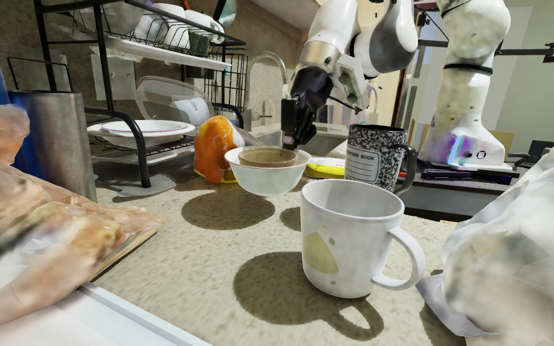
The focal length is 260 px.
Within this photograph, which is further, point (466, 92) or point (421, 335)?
point (466, 92)

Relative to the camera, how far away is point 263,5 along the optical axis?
1257 mm

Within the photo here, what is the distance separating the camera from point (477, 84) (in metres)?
0.655

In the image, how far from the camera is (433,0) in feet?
3.303

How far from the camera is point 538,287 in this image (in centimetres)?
19.0

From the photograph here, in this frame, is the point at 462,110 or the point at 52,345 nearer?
the point at 52,345

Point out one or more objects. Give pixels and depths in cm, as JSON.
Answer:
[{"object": "tall speckled mug", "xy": [372, 155], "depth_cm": 38.6}, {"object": "white mug", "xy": [337, 234], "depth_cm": 24.5}, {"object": "white bowl", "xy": [265, 178], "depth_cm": 39.3}]

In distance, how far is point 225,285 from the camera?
0.287m

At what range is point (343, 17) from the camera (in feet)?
1.668

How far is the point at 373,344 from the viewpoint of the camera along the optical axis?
22.9 cm

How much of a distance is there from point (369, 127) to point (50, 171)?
0.473 m

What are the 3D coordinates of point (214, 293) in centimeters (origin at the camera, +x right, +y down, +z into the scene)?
(-6.5, 12.7, 27.4)

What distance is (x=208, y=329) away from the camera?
0.234 meters

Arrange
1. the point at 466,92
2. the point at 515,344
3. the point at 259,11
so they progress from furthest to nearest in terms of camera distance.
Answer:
1. the point at 259,11
2. the point at 466,92
3. the point at 515,344

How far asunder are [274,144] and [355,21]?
3.025 ft

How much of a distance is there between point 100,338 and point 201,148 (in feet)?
1.329

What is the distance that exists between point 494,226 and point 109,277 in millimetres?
394

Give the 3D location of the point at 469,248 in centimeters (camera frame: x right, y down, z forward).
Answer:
(18.1, 7.1, 24.5)
